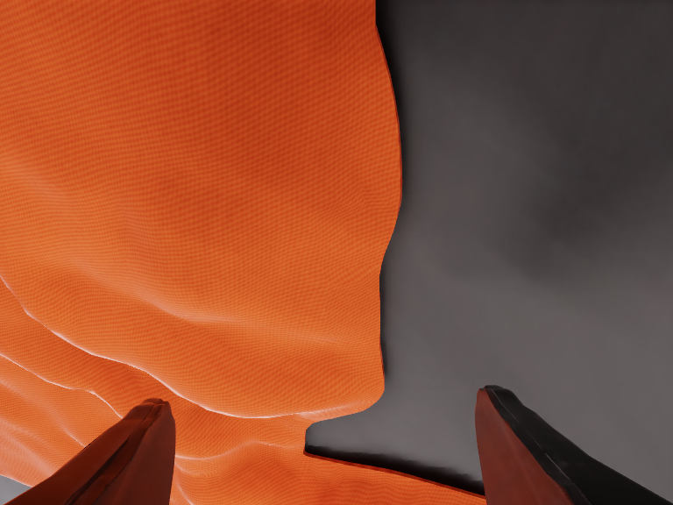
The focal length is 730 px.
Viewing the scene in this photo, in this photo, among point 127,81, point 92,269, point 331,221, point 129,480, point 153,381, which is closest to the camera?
point 129,480

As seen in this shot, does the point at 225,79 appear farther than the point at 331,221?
No

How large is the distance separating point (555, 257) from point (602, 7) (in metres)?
0.055

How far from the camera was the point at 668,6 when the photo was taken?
10.5 centimetres

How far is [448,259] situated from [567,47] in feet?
0.194

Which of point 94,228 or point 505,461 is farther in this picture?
point 94,228

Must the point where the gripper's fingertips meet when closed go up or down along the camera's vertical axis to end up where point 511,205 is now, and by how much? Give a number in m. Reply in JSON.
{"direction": "up", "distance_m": 0.033}

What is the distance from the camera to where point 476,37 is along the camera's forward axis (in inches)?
4.77

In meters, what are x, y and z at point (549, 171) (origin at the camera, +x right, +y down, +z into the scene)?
(0.039, -0.015, 0.134)

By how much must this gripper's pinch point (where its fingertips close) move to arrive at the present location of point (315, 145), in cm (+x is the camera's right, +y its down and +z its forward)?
(-0.2, -4.4, 0.2)

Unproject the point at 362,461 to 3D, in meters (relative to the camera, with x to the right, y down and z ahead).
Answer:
(0.009, 0.073, 0.256)

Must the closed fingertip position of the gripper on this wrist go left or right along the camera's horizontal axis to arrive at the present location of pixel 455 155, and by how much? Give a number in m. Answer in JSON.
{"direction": "right", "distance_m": 0.025}

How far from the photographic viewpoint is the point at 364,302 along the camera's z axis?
178mm

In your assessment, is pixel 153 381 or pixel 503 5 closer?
pixel 503 5

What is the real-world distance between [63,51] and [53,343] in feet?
0.446

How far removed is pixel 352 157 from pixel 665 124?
5.6 centimetres

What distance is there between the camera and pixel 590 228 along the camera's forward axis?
0.140 meters

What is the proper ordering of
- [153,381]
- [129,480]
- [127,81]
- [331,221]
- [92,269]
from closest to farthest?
[129,480] < [127,81] < [331,221] < [92,269] < [153,381]

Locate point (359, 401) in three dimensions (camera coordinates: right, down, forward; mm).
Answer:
(7, 43, 211)

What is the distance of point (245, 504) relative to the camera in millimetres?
277

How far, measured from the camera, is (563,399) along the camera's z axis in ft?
0.596

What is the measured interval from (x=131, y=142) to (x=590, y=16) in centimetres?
8.7

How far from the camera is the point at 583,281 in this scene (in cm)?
15.0

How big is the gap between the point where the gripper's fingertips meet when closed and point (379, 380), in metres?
0.069

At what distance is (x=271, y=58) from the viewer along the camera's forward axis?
0.124 meters

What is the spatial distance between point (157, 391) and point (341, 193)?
0.121 meters

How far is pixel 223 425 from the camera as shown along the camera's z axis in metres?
0.248
